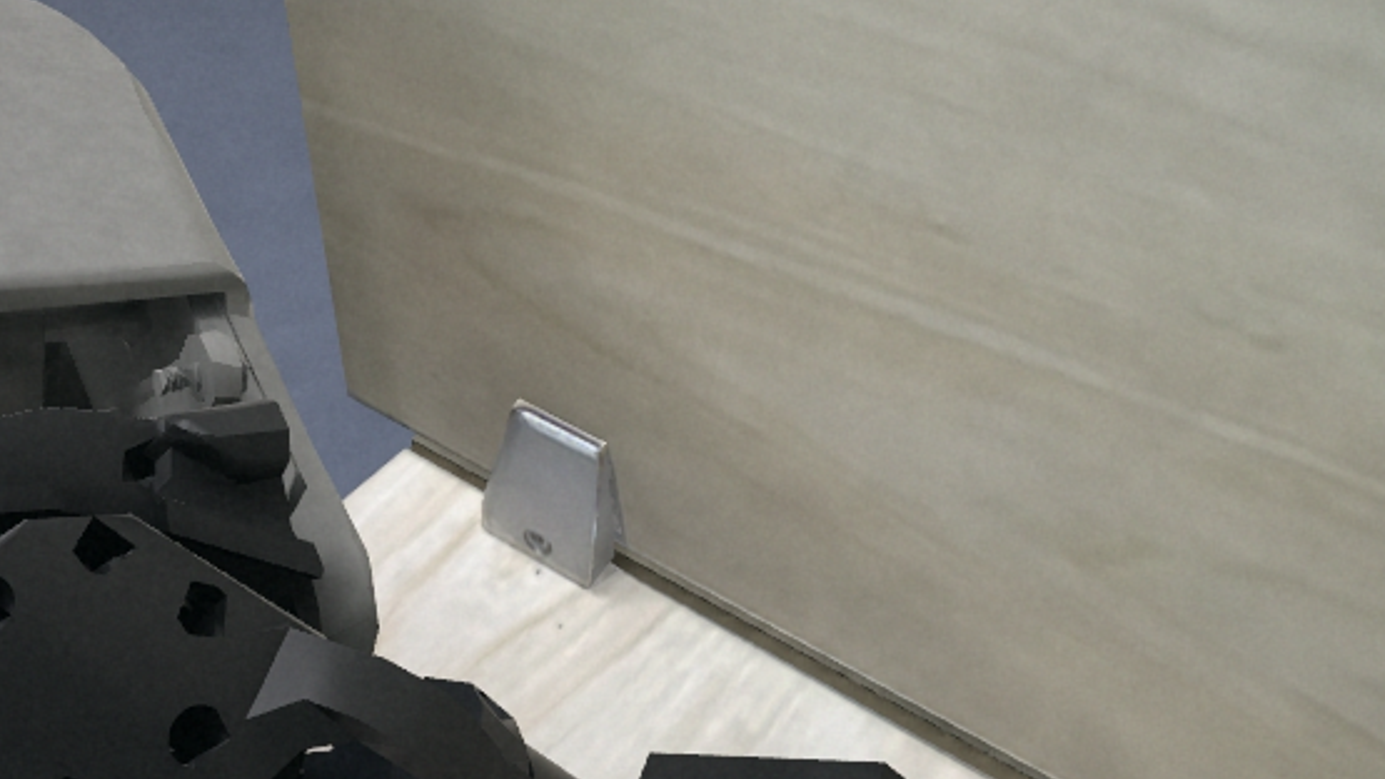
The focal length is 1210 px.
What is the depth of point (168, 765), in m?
0.131
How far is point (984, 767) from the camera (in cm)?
37.1
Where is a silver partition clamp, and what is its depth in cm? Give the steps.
Pixel: (562, 478)
Opposite edges: (494, 461), (611, 522)
Apparent span = sqrt((611 - 494)^2 + (522 - 461)^2) = 132 px
Physical span: about 4.4 cm
Depth = focal length * physical span / apparent span = 1210 * 4.4 / 132 = 40.3 cm
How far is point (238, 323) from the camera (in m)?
0.198
